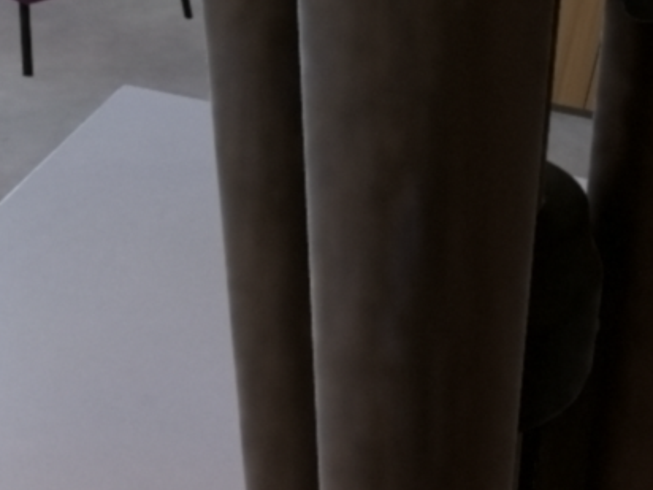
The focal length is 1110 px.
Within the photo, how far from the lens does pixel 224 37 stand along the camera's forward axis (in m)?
0.122

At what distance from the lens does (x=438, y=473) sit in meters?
0.094

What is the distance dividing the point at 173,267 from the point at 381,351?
1.639ft

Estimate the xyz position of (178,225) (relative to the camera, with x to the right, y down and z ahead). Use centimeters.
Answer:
(-8.0, -1.0, 61.9)

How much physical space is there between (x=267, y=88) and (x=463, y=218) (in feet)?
0.154

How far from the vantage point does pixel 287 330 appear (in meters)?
0.140

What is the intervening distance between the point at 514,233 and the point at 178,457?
387 millimetres

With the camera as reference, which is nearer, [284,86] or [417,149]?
[417,149]

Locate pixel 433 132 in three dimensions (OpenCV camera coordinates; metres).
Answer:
(0.008, -0.008, 0.078)

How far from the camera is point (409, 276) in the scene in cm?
8.4

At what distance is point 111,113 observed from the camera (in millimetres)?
735

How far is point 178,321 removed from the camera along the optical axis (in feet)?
1.769

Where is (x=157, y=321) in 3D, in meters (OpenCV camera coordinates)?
(-0.080, 0.037, 0.537)

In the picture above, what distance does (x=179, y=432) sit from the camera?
18.43 inches

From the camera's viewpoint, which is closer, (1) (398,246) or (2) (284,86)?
(1) (398,246)

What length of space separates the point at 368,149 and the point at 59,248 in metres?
0.524

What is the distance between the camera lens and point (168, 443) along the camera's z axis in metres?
0.461

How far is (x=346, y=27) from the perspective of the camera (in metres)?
0.076

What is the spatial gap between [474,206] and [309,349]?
2.52 inches
